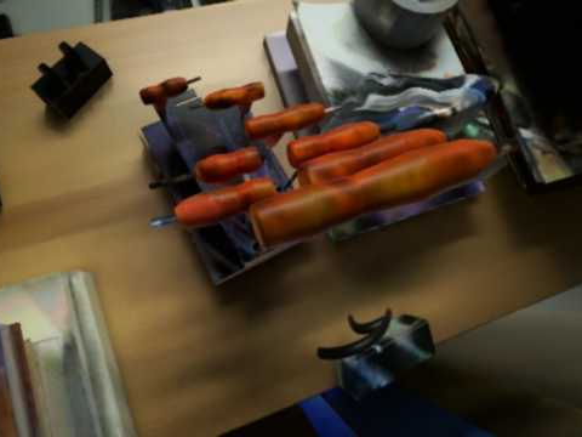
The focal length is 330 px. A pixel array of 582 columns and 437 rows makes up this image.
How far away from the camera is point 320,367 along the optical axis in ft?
1.21

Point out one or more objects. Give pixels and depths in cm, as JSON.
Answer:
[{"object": "hex key", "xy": [262, 129], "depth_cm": 25.1}]

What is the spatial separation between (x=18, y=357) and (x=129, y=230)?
0.17m

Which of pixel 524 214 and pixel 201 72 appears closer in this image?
pixel 201 72

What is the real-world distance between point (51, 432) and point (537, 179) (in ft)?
1.70

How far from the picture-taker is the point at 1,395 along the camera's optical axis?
0.19 meters

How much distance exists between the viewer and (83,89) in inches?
14.21

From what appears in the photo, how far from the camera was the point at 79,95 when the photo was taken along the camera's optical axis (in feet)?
1.19

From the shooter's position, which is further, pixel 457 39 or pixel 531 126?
pixel 457 39

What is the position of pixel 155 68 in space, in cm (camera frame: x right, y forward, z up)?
(-17.1, 40.5, 18.8)

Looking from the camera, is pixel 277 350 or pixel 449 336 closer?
pixel 277 350

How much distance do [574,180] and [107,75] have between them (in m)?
0.57

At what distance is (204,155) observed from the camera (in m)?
0.31

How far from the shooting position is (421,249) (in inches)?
16.73

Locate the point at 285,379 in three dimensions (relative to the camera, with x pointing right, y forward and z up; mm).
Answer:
(-7, 359, -174)

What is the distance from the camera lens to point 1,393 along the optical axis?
18.8cm

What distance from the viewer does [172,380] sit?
1.102 ft

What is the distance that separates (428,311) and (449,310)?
1.05 inches
